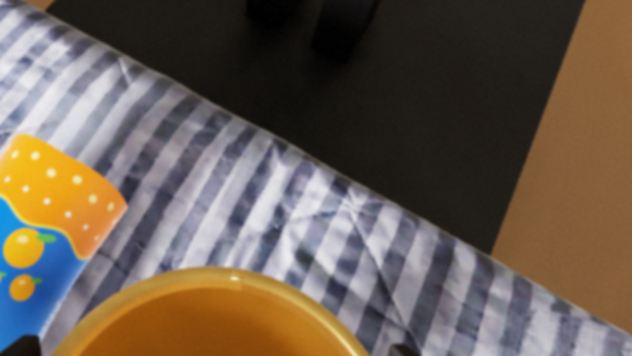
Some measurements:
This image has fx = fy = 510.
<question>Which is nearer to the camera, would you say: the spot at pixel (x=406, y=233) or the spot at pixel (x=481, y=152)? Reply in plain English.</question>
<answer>The spot at pixel (x=406, y=233) and the spot at pixel (x=481, y=152) differ in depth, and the closer of them is the spot at pixel (x=406, y=233).</answer>
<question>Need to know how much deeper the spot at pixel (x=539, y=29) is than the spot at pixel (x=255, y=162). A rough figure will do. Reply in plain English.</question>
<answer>In this image, the spot at pixel (x=539, y=29) is behind the spot at pixel (x=255, y=162) by roughly 44 cm.</answer>
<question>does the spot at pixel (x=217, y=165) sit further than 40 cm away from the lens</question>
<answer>Nope.</answer>
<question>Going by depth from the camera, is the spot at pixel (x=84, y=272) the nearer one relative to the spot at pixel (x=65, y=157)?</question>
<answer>Nope.</answer>
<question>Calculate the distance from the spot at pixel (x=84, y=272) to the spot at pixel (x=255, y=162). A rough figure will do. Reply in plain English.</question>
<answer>The 3D distance between the spot at pixel (x=84, y=272) and the spot at pixel (x=255, y=162) comes to 11 cm.</answer>
